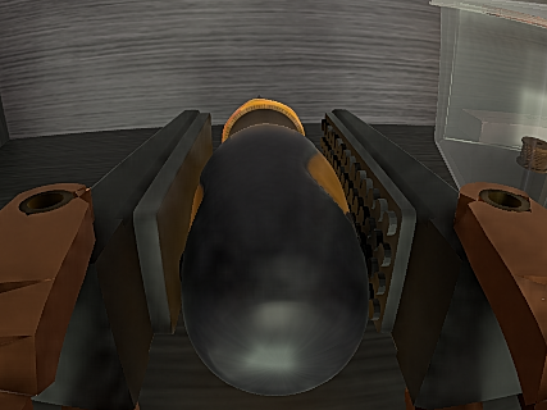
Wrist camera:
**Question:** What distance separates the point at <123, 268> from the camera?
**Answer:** 4.3 cm.

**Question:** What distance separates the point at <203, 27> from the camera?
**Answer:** 22.8 cm.

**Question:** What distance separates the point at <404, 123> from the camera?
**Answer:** 27.5 cm.

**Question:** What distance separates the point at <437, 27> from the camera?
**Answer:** 24.2 cm.

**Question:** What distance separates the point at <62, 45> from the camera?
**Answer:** 21.9 cm.

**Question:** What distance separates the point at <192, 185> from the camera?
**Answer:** 7.5 cm.

